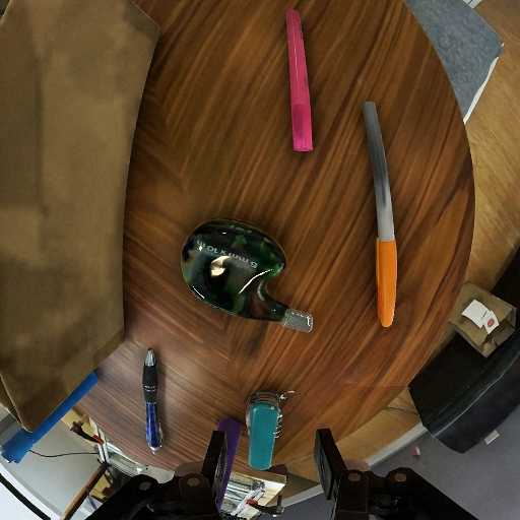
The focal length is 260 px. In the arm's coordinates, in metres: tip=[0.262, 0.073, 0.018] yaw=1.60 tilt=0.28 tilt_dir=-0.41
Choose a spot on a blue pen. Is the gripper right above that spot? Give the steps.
Blue pen: at (154, 432)
Spot straight below the gripper: (277, 388)
Gap right in the image ≈ -0.106 m
Gap up in the image ≈ -0.066 m
Image right, in the arm's axes = (cos(yaw), sin(yaw)) = (cos(1.60), sin(1.60)) = (-0.029, 1.000)
Image up, in the arm's axes = (-sin(yaw), cos(yaw)) = (-1.000, -0.029)
Move = gap right × image right + gap up × image up = -0.106 × (-0.029, 1.000) + (-0.066) × (-1.000, -0.029) = (0.069, -0.104) m
New position = tip + move = (0.262, 0.073) + (0.069, -0.104) = (0.331, -0.031) m
Length of the move = √(0.069² + (-0.104)²) = 0.125 m
Lined up (within 0.02 m)? 0.125 ≥ 0.02, so no
